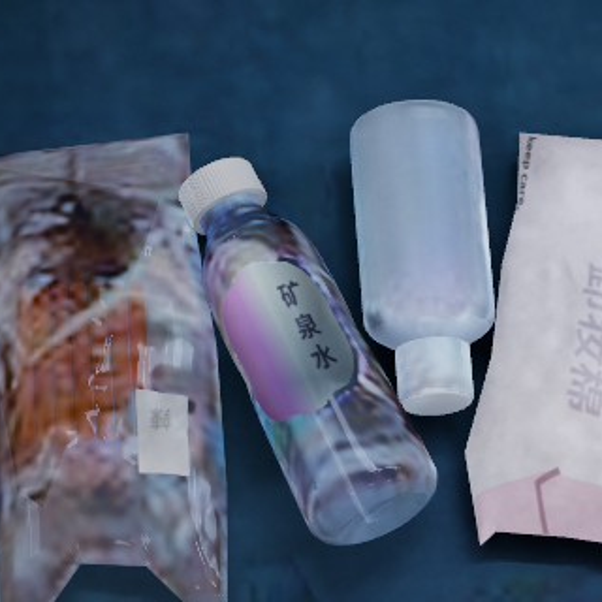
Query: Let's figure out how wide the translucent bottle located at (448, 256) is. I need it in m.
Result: 0.052 m.
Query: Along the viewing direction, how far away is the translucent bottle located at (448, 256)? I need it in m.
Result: 1.172 m.
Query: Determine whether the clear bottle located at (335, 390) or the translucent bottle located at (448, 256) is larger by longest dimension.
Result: The clear bottle.
